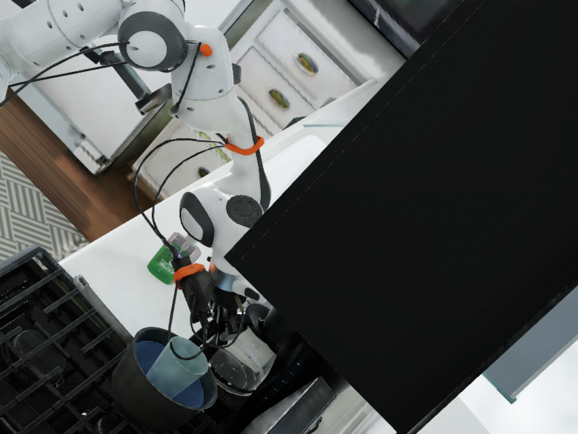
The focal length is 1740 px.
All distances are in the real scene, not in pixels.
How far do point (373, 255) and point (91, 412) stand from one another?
3.638 feet

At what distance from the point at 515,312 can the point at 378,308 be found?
0.175 meters

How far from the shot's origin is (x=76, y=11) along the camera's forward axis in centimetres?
295.7

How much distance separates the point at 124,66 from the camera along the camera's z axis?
10.973ft

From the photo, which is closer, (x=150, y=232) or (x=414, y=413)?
(x=414, y=413)

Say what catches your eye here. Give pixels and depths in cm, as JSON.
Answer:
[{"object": "saucepan", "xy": [129, 390], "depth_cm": 316.2}]

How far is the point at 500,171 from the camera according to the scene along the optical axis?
6.779 ft

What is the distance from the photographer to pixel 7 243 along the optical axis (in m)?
5.003

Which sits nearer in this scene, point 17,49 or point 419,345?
point 419,345

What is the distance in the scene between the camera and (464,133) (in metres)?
2.070

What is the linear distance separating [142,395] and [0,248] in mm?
1915

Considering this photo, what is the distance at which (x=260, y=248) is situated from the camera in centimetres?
221.1

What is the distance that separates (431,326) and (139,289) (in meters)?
1.492

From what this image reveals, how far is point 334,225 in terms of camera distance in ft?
7.101

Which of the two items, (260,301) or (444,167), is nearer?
(444,167)

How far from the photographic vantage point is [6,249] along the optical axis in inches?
195.97

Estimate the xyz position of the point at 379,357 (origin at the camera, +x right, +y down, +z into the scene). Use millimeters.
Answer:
(114, 175, 2189)

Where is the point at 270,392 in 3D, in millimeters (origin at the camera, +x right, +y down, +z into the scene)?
(-36, 335, 3338)
